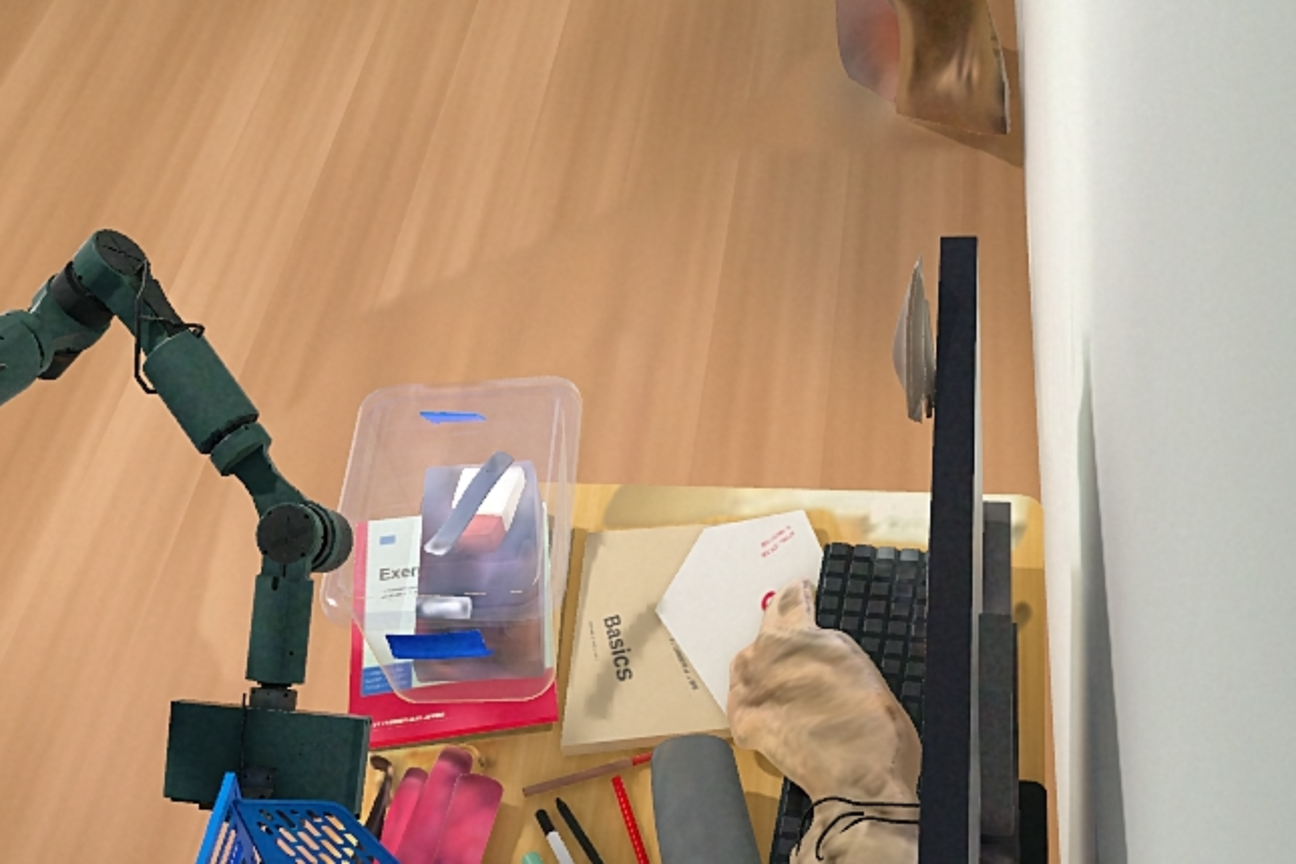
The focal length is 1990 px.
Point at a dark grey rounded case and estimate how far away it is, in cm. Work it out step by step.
Pixel: (698, 828)
Endpoints: (653, 810), (743, 795)
Span in pixels = sqrt((743 - 653)**2 + (810 - 795)**2) = 91 px
Real span ~ 7.3 cm
Distance = focal length * real span / span in pixels = 1990 * 7.3 / 91 = 159.6 cm
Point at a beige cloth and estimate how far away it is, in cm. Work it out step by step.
Pixel: (848, 748)
Endpoints: (767, 758), (879, 672)
Span in pixels = sqrt((879 - 767)**2 + (758 - 672)**2) = 141 px
Real span ~ 12.0 cm
Distance = focal length * real span / span in pixels = 1990 * 12.0 / 141 = 169.4 cm
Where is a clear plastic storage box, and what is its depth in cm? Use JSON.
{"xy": [396, 650], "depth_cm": 167.4}
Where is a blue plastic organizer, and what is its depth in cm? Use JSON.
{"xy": [230, 786], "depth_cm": 142.4}
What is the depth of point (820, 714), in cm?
163.1
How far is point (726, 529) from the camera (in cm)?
186.7
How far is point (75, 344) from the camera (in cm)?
169.9
